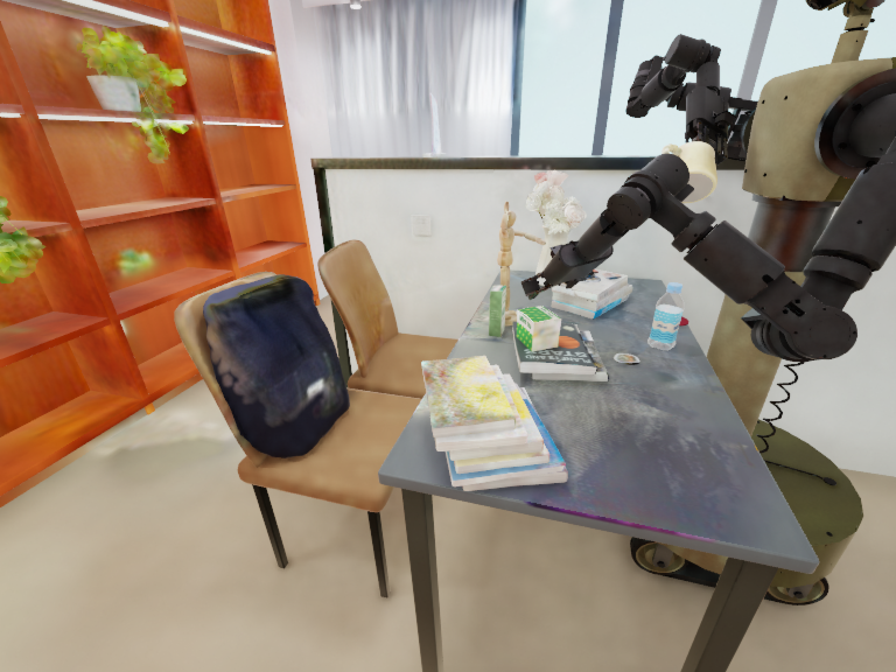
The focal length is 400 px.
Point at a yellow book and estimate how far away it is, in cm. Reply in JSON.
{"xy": [455, 393], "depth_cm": 66.8}
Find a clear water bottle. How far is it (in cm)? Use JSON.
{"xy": [662, 330], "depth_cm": 100.5}
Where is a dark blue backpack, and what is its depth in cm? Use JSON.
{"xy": [291, 354], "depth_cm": 111.3}
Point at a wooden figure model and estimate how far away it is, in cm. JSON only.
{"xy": [508, 260], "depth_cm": 110.1}
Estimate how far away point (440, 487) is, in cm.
63.8
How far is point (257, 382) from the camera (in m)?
1.01
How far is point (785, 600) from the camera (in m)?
1.16
